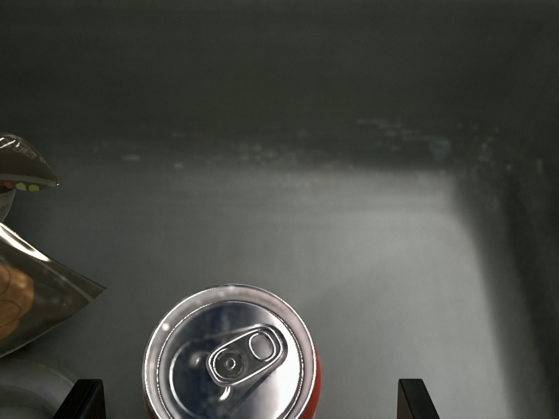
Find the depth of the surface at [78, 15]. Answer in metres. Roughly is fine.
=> approximately 0.27 meters
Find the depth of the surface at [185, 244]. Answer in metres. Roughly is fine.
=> approximately 0.32 meters
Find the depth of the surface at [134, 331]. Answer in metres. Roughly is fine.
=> approximately 0.30 meters
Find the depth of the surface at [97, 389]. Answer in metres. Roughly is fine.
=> approximately 0.17 meters
